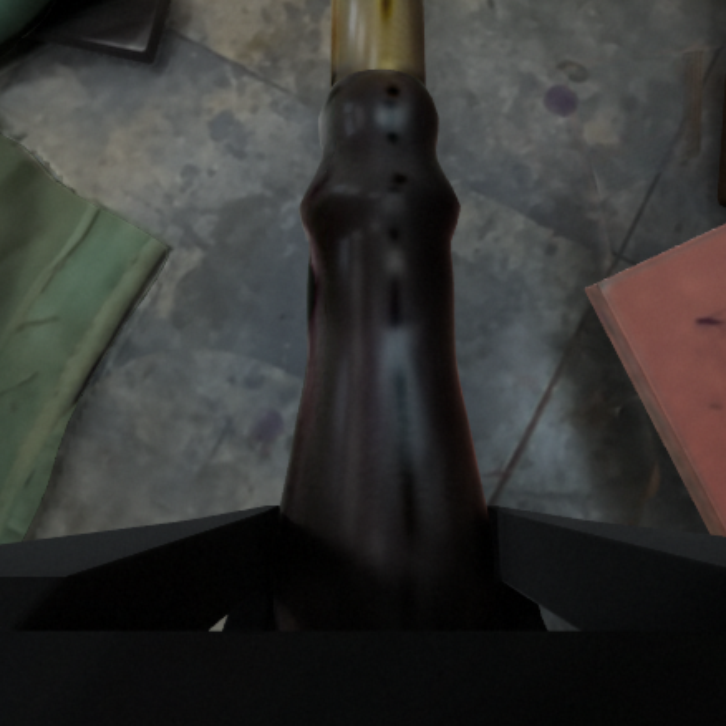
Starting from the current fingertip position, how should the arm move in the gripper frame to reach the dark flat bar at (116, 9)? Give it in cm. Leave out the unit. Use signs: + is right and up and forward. [-12.8, +16.2, +23.8]
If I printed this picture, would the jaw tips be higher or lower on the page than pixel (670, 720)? higher
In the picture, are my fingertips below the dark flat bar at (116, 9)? yes
